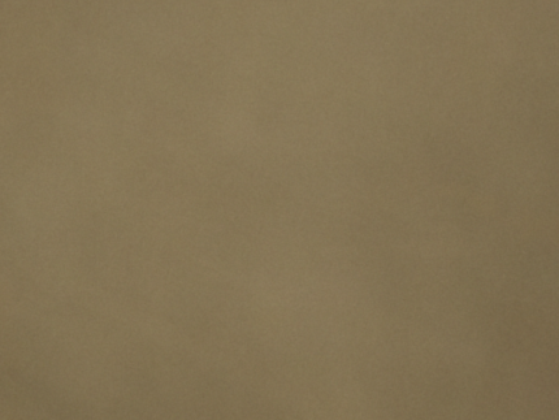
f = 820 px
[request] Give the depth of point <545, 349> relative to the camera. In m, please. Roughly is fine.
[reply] 0.06 meters
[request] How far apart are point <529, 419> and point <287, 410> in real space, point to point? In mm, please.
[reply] 21 millimeters
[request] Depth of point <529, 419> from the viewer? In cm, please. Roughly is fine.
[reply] 7 centimeters
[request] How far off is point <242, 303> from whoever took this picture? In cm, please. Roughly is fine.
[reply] 7 centimeters
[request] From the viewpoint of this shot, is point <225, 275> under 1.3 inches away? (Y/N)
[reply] N
